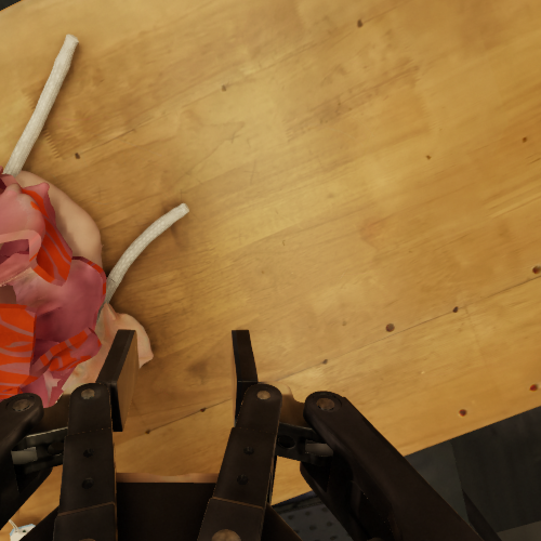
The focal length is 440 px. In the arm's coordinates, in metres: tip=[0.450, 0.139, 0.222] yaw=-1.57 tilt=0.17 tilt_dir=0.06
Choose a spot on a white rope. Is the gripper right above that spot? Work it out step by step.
White rope: at (66, 51)
Spot straight below the gripper: (201, 237)
Error right in the image: about -0.123 m
Error up in the image: about 0.175 m
Image right, in the arm's axes = (cos(yaw), sin(yaw)) = (cos(-1.57), sin(-1.57)) = (0.001, -1.000)
Image up, in the arm's axes = (-sin(yaw), cos(yaw)) = (1.000, 0.001)
Move = error right * image right + error up * image up = -0.123 * (0.001, -1.000) + 0.175 * (1.000, 0.001) = (0.175, 0.123) m
New position = tip + move = (0.450, 0.139) + (0.175, 0.123) = (0.625, 0.262) m
Distance to move = sqrt(0.175^2 + 0.123^2) = 0.214 m
Lined up (within 0.02 m)? 0.214 >= 0.02, so no
